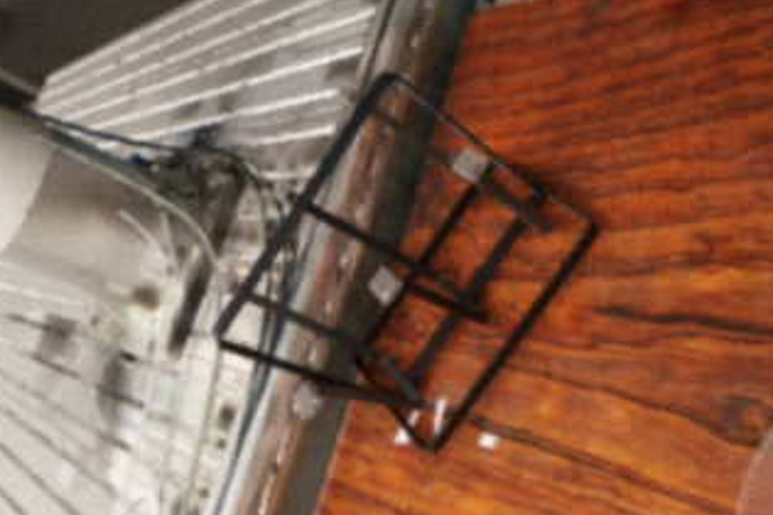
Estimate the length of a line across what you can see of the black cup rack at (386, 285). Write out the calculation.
Physical size ≈ 19.6 cm
Edges: (274, 189), (506, 360)
Size in the image = √((506 - 274)² + (360 - 189)²) = 288 px
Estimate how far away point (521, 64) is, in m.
0.57
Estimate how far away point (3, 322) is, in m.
1.07
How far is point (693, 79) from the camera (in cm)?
45.2
